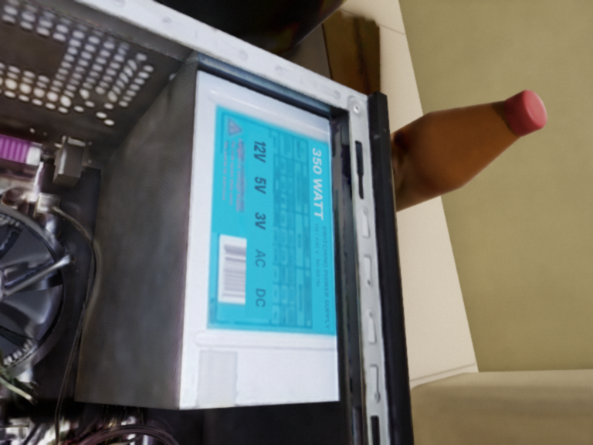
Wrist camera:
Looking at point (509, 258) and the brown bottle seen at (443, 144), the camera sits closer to the brown bottle seen at (443, 144).
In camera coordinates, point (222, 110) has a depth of 0.200 meters.
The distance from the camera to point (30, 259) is 0.240 meters.
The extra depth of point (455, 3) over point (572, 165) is 0.110 meters.
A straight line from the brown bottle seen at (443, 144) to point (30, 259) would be 0.286 meters long.
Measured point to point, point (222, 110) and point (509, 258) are 0.400 meters apart.
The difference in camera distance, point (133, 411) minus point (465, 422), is -0.098 meters.
